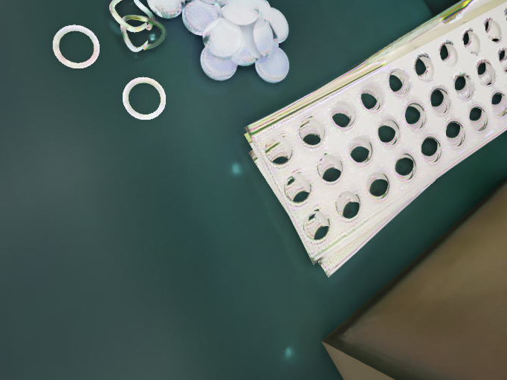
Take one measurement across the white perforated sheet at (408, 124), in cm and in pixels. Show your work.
True span ≈ 12.5 cm
Edge pixels: (375, 60), (436, 179)
Apparent span = √((436 - 375)² + (179 - 60)²) = 134 px
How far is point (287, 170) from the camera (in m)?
0.37
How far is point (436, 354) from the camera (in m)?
0.28
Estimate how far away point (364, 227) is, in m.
0.39
